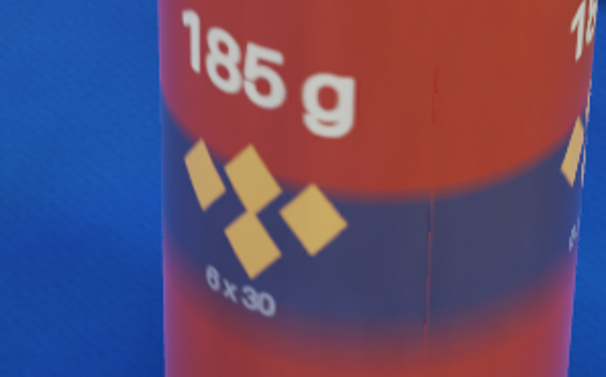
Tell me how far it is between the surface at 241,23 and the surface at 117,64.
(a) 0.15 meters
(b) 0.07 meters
(a)
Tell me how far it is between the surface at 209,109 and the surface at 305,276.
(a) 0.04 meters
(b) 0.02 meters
(b)
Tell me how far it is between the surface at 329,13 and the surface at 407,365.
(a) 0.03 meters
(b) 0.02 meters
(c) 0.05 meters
(c)
